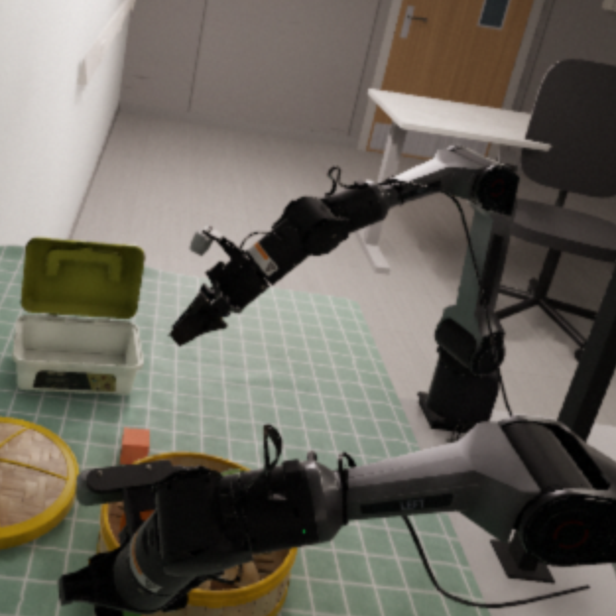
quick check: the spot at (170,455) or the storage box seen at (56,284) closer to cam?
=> The spot at (170,455).
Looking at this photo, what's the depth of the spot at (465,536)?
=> 109.8 cm.
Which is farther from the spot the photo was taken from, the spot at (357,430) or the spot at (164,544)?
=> The spot at (357,430).
